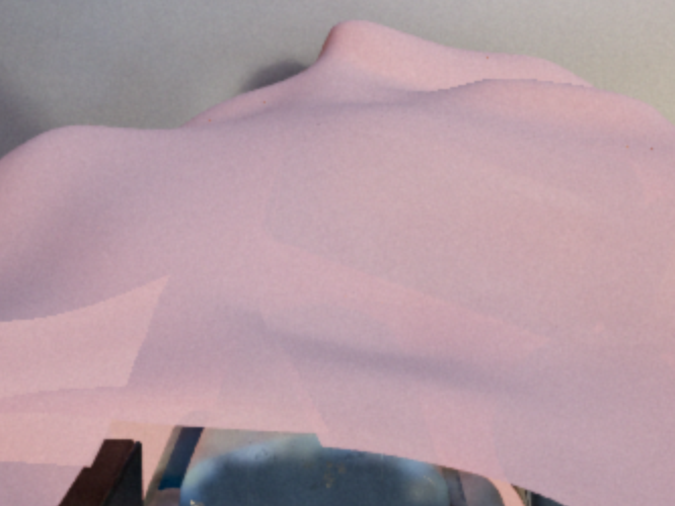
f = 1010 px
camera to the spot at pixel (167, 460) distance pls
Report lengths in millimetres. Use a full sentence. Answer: The spot at pixel (167, 460) is at a depth of 245 millimetres.
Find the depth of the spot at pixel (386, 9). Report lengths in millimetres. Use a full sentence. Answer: The scene depth at the spot at pixel (386, 9) is 276 millimetres.
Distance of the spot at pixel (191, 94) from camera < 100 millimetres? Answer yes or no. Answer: no
